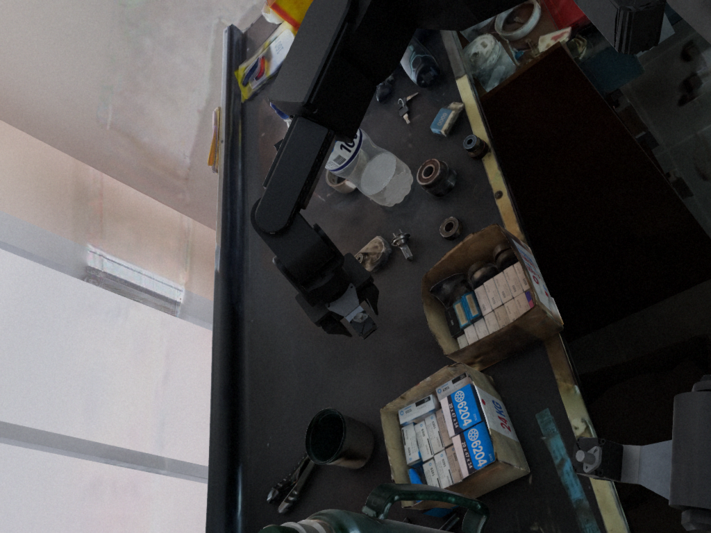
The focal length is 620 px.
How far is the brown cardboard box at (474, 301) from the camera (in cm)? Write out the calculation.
Physical size ≈ 15.6 cm
Endpoints: (427, 324), (540, 271)
Size in the image = √((540 − 427)² + (324 − 271)²) = 125 px
Depth = focal length × physical size / size in the image = 620 × 15.6 / 125 = 77.4 cm
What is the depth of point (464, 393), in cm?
72.9
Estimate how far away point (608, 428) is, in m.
1.262
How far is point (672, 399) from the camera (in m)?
1.201
